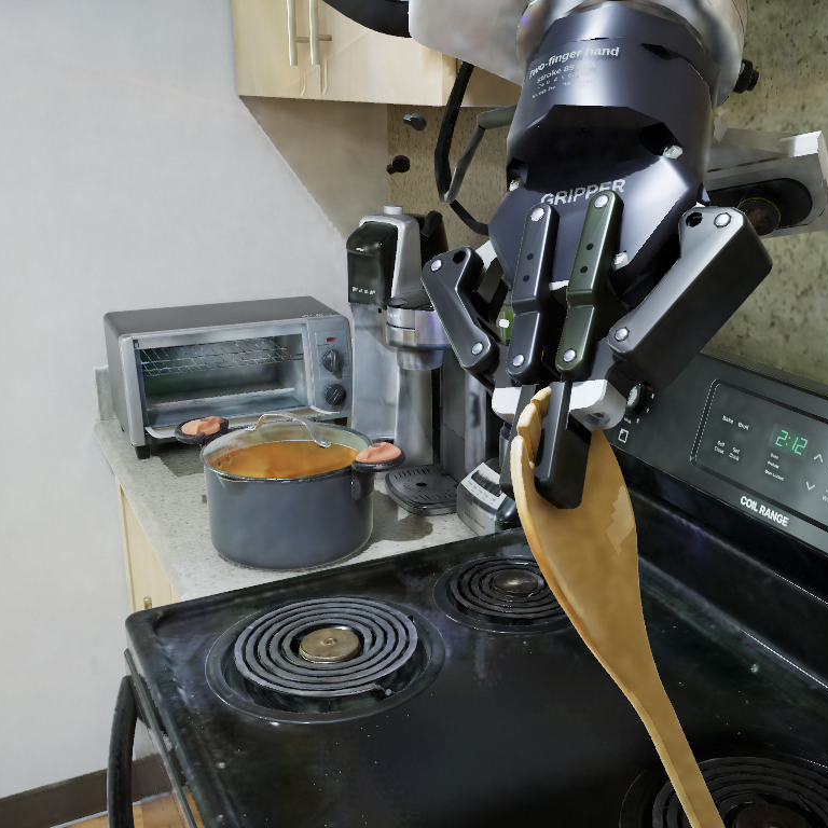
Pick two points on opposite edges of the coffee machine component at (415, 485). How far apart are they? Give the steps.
True size ≈ 9.1 cm
Edge pixels: (393, 485), (452, 485)
Size in the image = 452 - 393 = 59 px
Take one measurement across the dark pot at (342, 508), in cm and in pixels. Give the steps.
True size ≈ 21.6 cm
Edge pixels: (209, 523), (372, 501)
Size in the image = sqrt((372 - 209)^2 + (523 - 501)^2) = 164 px
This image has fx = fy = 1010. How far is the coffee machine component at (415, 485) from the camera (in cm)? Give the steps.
Distance = focal length * true size / size in the image = 1010 * 9.1 / 59 = 155.8 cm
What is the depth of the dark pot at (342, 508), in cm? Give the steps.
Distance = focal length * true size / size in the image = 1010 * 21.6 / 164 = 133.0 cm
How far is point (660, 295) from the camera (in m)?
0.316
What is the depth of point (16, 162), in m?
1.707
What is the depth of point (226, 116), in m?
1.852
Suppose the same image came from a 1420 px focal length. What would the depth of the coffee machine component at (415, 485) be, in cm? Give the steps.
Distance = focal length * true size / size in the image = 1420 * 9.1 / 59 = 219.0 cm
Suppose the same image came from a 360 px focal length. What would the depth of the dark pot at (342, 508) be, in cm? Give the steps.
Distance = focal length * true size / size in the image = 360 * 21.6 / 164 = 47.4 cm
